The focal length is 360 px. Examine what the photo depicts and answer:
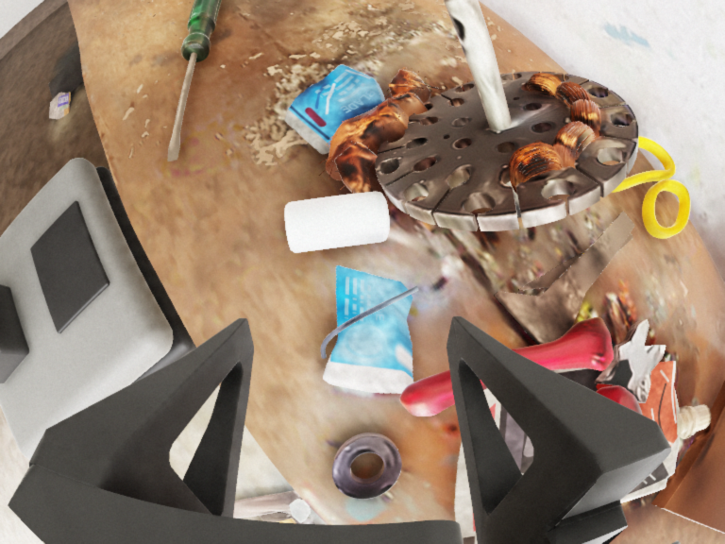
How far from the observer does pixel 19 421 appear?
1.366ft

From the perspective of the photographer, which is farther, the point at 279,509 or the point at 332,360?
the point at 279,509

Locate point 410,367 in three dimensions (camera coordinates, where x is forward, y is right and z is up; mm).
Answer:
(183, 25, -50)

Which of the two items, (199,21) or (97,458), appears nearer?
(97,458)

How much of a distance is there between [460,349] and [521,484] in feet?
0.158

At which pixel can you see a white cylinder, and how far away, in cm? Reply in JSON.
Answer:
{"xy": [344, 210], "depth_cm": 17.6}

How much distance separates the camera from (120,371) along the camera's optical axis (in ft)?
1.524

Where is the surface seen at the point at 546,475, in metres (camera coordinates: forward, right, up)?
(0.054, 0.035, -0.038)

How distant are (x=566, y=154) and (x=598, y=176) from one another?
1.8 cm

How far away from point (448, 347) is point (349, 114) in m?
0.160

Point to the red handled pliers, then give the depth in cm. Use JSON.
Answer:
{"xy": [632, 372], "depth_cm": 17.0}

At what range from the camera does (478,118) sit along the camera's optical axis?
0.576 feet

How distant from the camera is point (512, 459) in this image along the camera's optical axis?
8.9cm

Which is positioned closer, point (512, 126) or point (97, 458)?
point (97, 458)

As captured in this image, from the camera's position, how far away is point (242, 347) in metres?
0.105

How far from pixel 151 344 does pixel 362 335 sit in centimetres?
44.7

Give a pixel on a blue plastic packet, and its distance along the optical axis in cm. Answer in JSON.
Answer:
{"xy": [377, 336], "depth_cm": 17.9}

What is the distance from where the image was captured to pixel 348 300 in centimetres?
18.7

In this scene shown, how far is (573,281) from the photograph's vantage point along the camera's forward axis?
0.192m

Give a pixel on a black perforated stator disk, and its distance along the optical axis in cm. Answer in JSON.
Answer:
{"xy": [503, 127], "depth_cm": 15.9}

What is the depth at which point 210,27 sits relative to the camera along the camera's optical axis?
0.226 metres

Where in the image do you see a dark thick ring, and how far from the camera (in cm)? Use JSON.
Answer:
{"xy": [342, 461], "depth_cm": 16.6}
